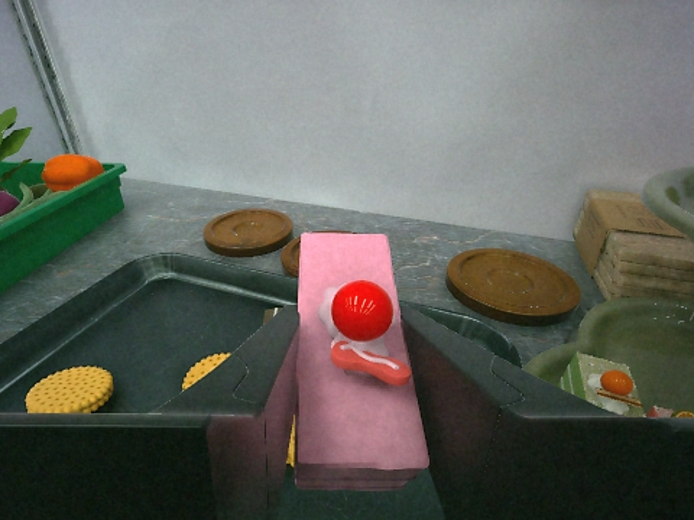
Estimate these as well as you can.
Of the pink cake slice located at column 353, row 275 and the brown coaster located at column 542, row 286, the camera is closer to the pink cake slice.
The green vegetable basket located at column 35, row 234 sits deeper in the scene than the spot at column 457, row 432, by 28.5 centimeters.
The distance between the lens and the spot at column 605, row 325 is 30.9 centimeters.
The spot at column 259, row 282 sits 33.1 centimeters from the camera.
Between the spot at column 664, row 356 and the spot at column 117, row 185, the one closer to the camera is the spot at column 664, row 356.
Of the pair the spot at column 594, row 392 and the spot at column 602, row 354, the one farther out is the spot at column 602, row 354.
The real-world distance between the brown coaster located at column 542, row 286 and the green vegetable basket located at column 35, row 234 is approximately 51.0 centimeters.
